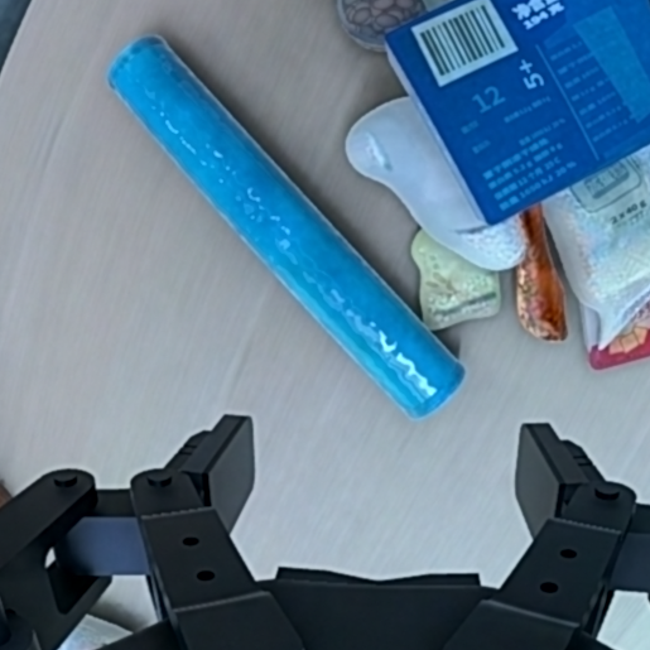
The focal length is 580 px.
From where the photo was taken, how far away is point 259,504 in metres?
0.41

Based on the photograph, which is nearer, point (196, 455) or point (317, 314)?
point (196, 455)

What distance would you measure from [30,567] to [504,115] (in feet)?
0.79

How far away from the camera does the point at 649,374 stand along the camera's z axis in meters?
0.36

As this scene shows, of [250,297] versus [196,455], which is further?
[250,297]

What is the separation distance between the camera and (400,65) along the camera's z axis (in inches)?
9.45

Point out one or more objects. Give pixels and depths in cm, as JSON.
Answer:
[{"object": "blue tube", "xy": [145, 82], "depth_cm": 31.6}, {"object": "blue box", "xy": [552, 110], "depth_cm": 23.3}]

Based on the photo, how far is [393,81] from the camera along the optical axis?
34.0cm

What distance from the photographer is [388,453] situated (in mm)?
391

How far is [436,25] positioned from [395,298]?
15.9cm

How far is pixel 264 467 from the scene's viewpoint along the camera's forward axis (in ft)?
1.33

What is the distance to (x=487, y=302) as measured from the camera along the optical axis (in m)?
0.35

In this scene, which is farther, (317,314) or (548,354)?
(548,354)

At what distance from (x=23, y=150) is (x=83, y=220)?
3.03 inches

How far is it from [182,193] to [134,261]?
0.06m

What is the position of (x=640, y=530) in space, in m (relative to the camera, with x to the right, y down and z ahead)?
(0.057, 0.041, 0.093)

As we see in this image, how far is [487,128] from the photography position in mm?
240

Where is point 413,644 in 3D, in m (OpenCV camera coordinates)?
(0.011, 0.042, 0.067)
